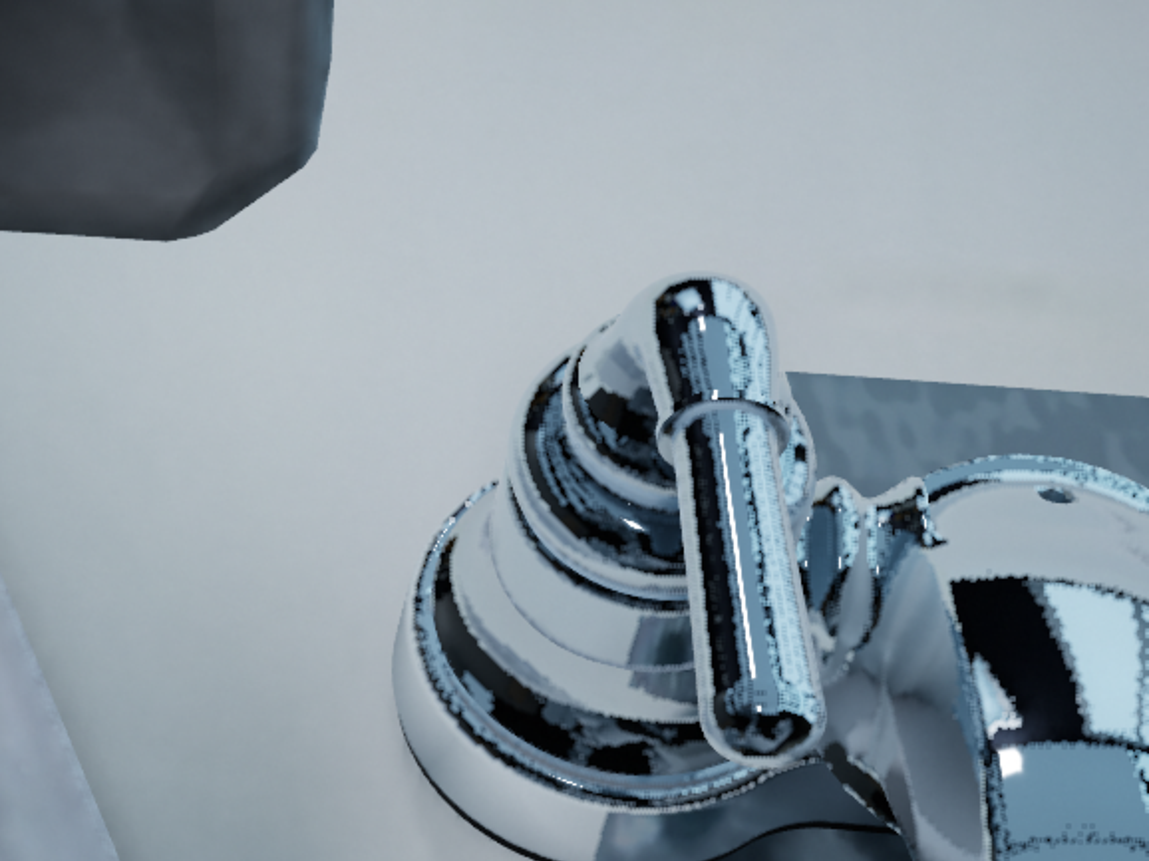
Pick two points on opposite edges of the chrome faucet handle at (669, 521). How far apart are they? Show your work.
True size ≈ 3.9 cm
Edges: (489, 529), (809, 516)
Size in pixels = √((809 - 489)² + (529 - 516)²) = 320 px
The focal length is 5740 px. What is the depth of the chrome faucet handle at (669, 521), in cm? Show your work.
Distance from the camera = focal length × true size / size in pixels = 5740 × 3.9 / 320 = 70.0 cm
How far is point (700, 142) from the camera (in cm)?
78.4
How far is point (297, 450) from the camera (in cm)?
74.3
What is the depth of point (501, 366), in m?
0.76
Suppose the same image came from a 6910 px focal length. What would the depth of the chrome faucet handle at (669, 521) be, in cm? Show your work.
Distance from the camera = focal length × true size / size in pixels = 6910 × 3.9 / 320 = 84.2 cm
